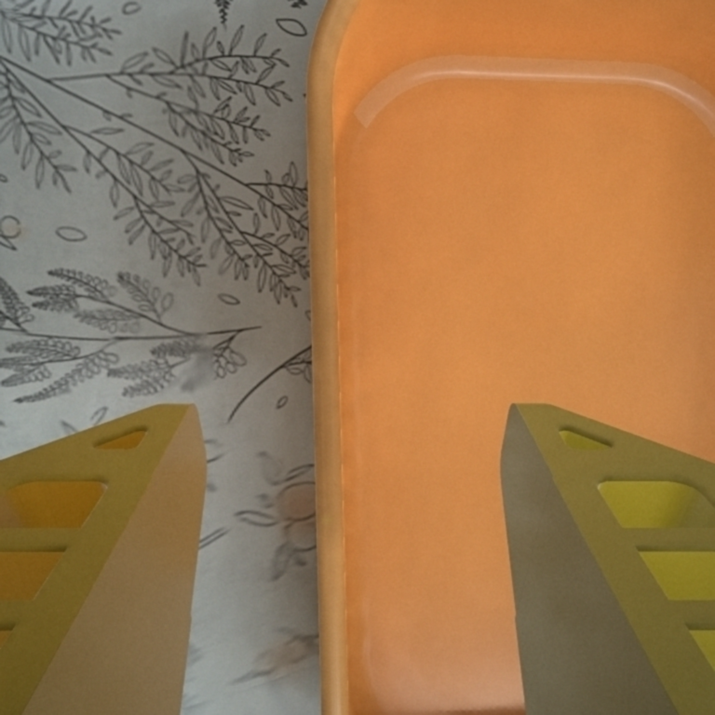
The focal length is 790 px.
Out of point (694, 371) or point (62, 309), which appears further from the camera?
point (694, 371)

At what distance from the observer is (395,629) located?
9.27 inches

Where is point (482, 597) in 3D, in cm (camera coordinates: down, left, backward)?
(7.2, -3.8, -24.0)

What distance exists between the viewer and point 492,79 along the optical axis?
246 mm

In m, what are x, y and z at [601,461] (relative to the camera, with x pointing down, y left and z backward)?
(0.012, -0.027, -0.089)

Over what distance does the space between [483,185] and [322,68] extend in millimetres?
87

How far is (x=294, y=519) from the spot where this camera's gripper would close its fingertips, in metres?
0.131

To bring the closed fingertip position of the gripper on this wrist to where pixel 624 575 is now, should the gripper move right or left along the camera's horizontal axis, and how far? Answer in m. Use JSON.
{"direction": "right", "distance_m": 0.024}

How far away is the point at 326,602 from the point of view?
16.7cm

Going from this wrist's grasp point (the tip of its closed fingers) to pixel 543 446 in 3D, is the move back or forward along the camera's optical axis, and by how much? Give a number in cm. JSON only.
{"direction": "back", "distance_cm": 1.8}

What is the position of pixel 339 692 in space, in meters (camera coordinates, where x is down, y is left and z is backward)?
(0.070, 0.004, -0.167)

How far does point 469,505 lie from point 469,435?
0.021 meters

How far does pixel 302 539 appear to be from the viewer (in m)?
0.235

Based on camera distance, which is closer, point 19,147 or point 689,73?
point 19,147

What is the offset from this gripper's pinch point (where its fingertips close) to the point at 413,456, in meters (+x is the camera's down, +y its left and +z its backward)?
(0.019, -0.017, -0.128)

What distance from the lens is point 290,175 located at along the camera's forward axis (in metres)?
0.238

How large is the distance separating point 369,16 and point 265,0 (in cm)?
5.8

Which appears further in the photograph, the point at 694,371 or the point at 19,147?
the point at 694,371

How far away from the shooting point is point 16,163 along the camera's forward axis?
0.739ft

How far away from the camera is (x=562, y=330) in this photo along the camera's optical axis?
0.810 feet

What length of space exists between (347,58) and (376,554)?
0.455 feet

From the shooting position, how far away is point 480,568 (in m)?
0.240

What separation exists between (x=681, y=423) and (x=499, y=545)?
2.79 inches

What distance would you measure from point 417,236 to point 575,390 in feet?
0.225

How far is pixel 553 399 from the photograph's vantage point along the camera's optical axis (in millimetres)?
246
